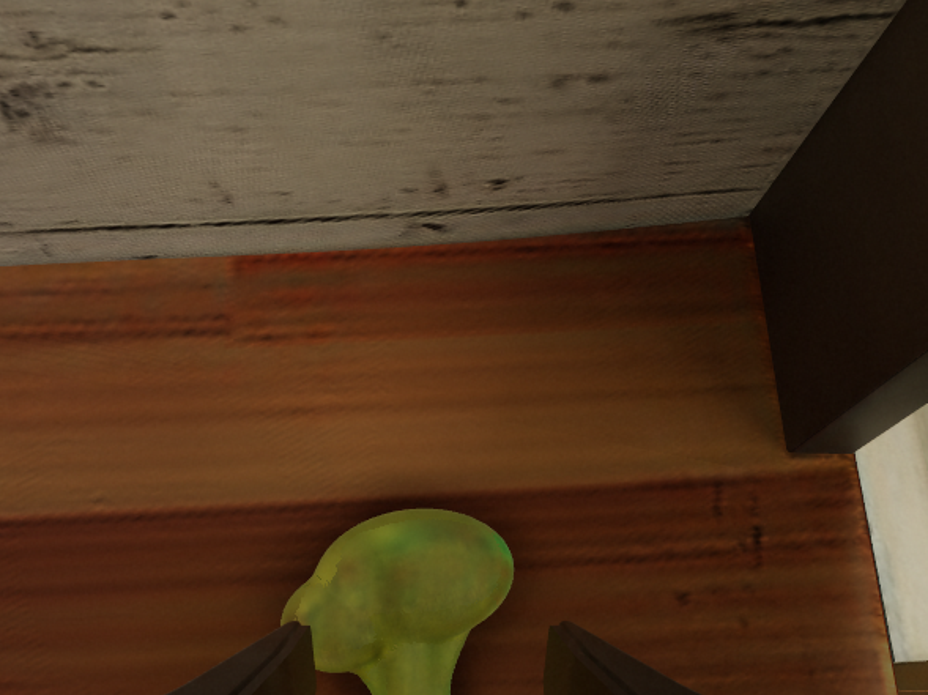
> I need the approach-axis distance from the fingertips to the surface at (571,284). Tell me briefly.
Around 84 millimeters to go.
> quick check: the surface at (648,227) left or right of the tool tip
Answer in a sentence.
For the surface at (648,227), it's right.
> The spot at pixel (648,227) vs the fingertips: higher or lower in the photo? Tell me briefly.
In the photo, the spot at pixel (648,227) appears higher than the fingertips.
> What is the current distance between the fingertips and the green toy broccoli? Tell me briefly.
Close to 29 millimeters.
